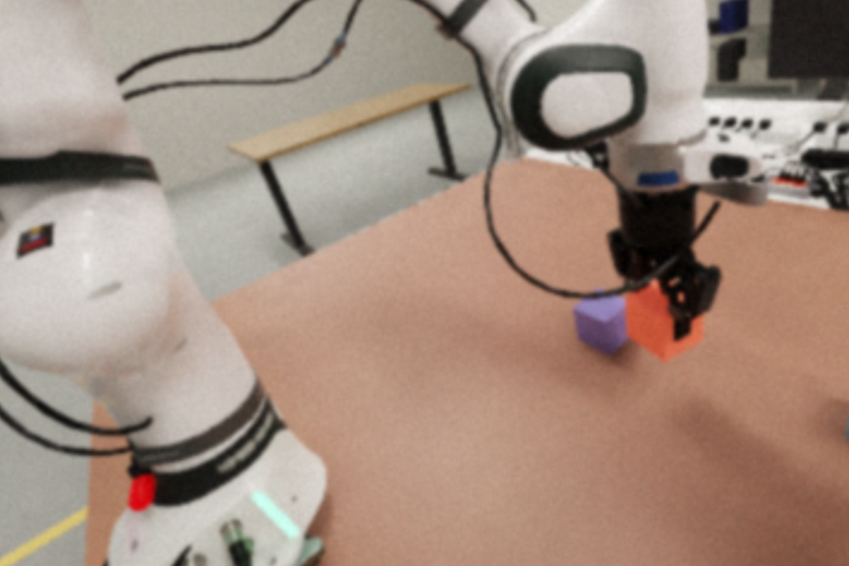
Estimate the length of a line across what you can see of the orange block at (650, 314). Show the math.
Real size: about 9.1 cm
Endpoints: (626, 297), (693, 345)
Size in pixels = sqrt((693 - 626)^2 + (345 - 297)^2) = 82 px
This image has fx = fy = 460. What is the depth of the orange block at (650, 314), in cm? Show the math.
Depth = focal length * real size / size in pixels = 460 * 9.1 / 82 = 51.0 cm
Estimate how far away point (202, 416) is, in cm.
41.0
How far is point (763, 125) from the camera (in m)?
1.225
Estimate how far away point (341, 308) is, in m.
0.922
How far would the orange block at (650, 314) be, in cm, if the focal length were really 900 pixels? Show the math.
Depth = focal length * real size / size in pixels = 900 * 9.1 / 82 = 99.9 cm
